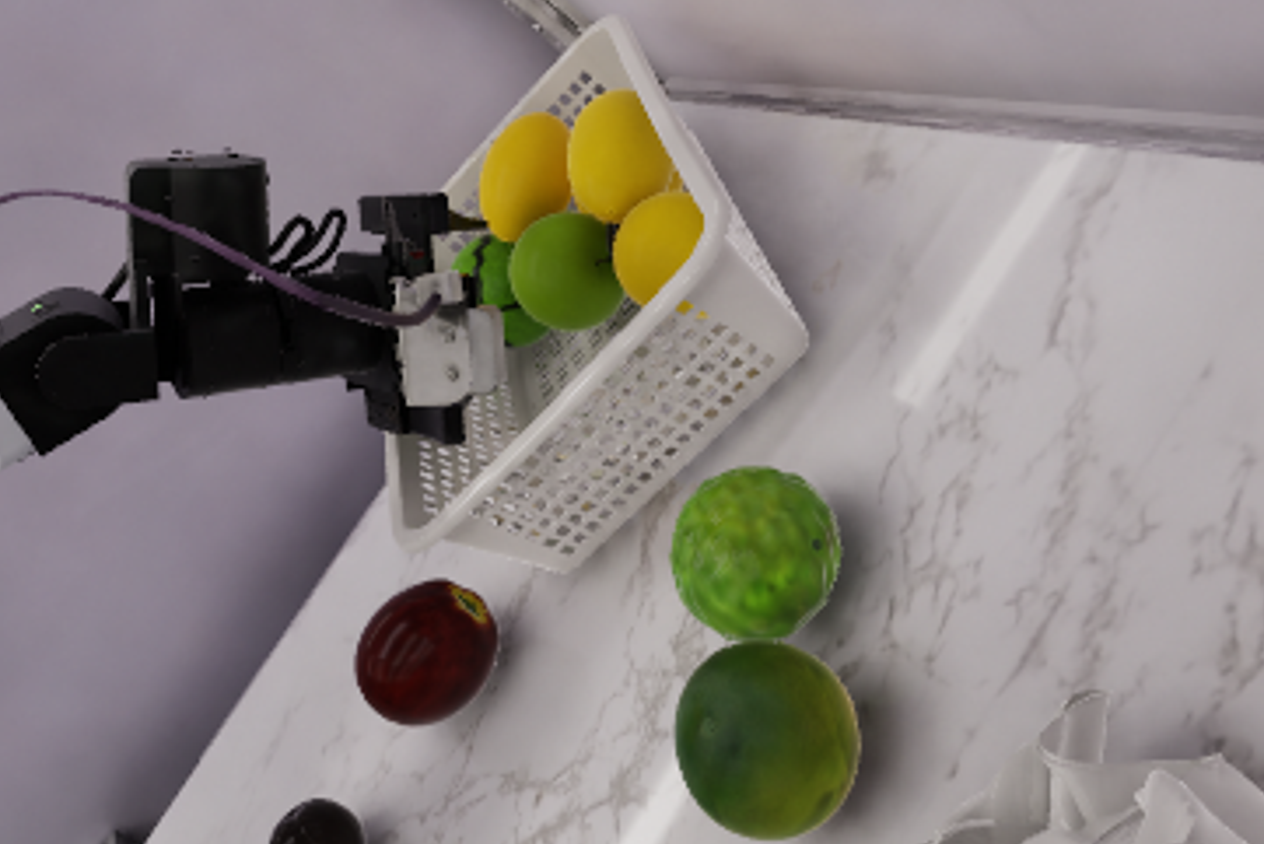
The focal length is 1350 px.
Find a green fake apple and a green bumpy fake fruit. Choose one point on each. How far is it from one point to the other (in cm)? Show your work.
Green fake apple: pixel (568, 288), depth ≈ 84.2 cm
Green bumpy fake fruit: pixel (768, 586), depth ≈ 55.9 cm
Offset across the image ≈ 13.9 cm
Depth offset = 84.2 - 55.9 = 28.3 cm
Distance = √(offset across the image² + depth offset²) = √(13.9² + 28.3²) = 31.5 cm
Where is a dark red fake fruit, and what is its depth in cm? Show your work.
Position in the image: (425, 670)
Edges: (384, 717), (470, 588)
Size in pixels = √((470 - 384)² + (717 - 588)²) = 155 px
True size ≈ 8.4 cm
Depth = focal length × true size / size in pixels = 1350 × 8.4 / 155 = 73.2 cm
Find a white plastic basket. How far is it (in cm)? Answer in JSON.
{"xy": [730, 260], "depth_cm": 65.5}
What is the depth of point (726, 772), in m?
0.504
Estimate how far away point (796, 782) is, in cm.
49.6
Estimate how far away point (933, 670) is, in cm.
52.9
